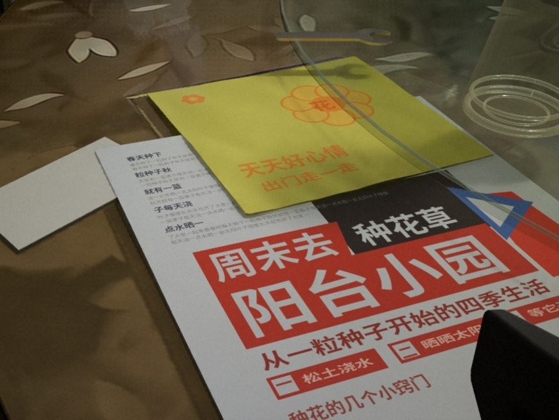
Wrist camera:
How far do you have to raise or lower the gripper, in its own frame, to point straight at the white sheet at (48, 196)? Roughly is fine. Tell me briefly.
The gripper should go 12 cm down.

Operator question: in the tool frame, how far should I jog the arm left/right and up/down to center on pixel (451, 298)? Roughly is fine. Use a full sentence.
It's 11 cm to the right and 12 cm down in the gripper's frame.

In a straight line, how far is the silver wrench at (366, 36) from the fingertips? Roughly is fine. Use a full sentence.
The silver wrench at (366, 36) sits 42 cm from the gripper's fingertips.

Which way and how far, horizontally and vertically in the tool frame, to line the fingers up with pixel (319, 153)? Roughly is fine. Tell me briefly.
You'd move 7 cm to the right and 11 cm down.

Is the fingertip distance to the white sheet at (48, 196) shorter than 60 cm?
Yes.

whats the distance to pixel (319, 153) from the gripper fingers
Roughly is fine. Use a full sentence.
The straight-line distance between the gripper tips and pixel (319, 153) is 32 cm.

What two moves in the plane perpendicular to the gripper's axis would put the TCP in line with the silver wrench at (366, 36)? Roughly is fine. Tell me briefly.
Shift 12 cm to the right and 8 cm down.

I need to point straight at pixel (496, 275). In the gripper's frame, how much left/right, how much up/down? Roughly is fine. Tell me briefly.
It's 14 cm to the right and 12 cm down.

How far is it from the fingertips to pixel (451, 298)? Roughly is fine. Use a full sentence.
The gap between the jaw tips and pixel (451, 298) is about 24 cm.

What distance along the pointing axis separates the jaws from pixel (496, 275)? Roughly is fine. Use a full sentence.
The approach-axis offset between the TCP and pixel (496, 275) is 18 cm.

